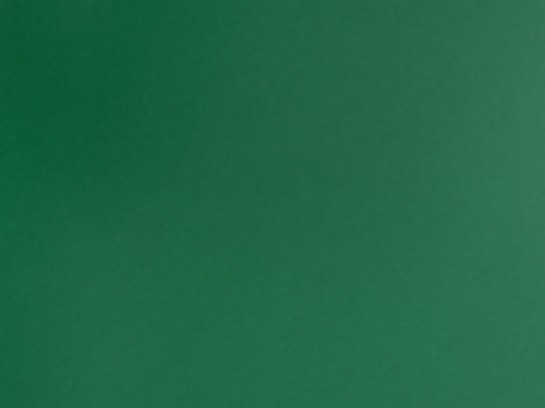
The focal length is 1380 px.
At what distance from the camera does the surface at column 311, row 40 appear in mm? 224 millimeters
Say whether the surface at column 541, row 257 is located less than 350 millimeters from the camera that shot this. yes
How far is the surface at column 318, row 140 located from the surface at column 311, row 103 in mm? 7 millimeters
